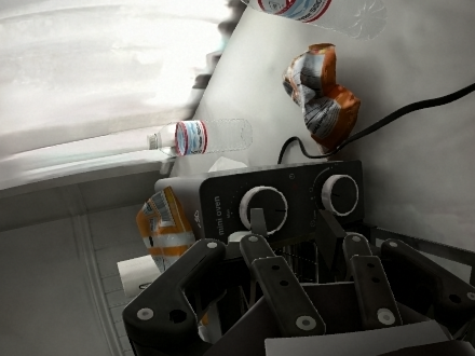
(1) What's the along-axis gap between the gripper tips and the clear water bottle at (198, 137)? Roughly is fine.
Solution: About 31 centimeters along the axis.
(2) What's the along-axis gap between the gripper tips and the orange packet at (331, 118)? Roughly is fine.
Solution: About 14 centimeters along the axis.
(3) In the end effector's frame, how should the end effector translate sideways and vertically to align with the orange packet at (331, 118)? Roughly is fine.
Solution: Move 7 centimeters right and 6 centimeters up.
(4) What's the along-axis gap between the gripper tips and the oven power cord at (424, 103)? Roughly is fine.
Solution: About 5 centimeters along the axis.
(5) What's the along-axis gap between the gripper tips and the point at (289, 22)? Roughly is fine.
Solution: About 29 centimeters along the axis.
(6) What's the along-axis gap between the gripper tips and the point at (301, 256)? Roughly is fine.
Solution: About 20 centimeters along the axis.
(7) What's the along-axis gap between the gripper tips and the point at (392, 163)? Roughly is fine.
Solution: About 12 centimeters along the axis.
